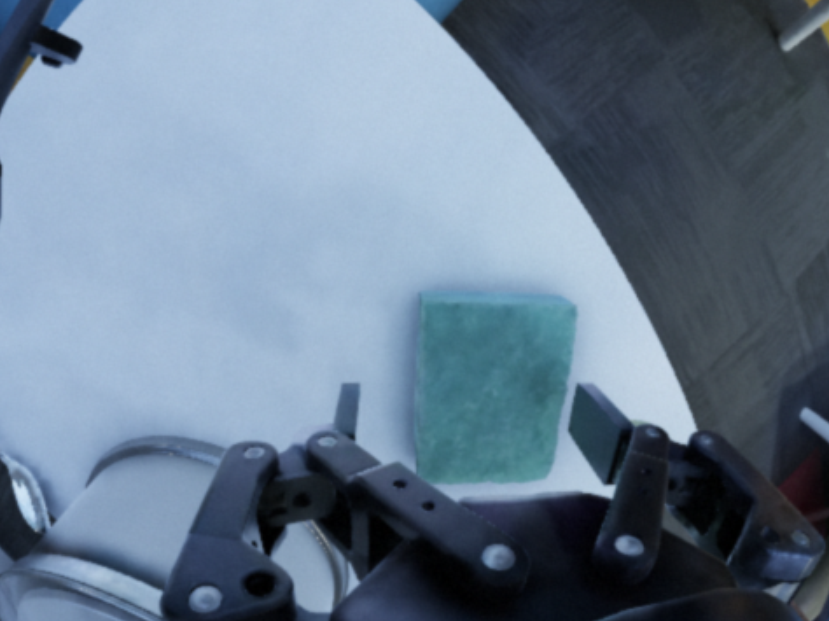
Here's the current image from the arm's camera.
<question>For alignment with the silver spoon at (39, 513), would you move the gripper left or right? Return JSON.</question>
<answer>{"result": "left"}</answer>
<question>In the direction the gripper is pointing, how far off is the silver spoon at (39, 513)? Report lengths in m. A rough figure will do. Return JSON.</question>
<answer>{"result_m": 0.02}</answer>
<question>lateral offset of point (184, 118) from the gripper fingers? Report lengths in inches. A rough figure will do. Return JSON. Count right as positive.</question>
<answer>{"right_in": -5}</answer>
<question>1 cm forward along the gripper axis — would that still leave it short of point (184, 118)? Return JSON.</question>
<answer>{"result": true}</answer>
